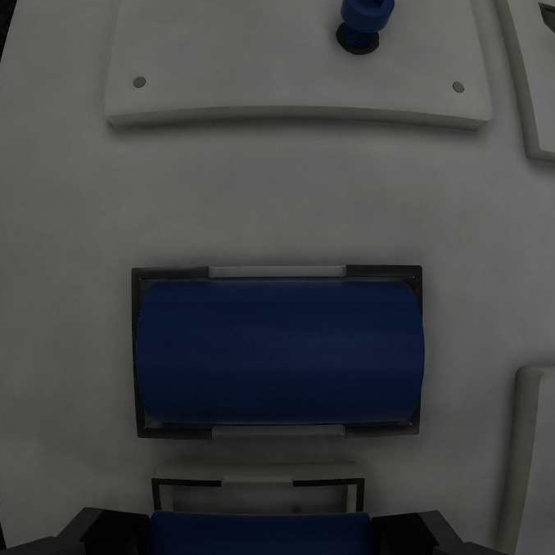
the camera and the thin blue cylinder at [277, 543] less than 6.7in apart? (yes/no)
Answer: Yes
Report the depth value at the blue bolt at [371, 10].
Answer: Roughly 3.6in from the viewpoint.
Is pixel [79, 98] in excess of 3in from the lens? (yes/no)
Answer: Yes
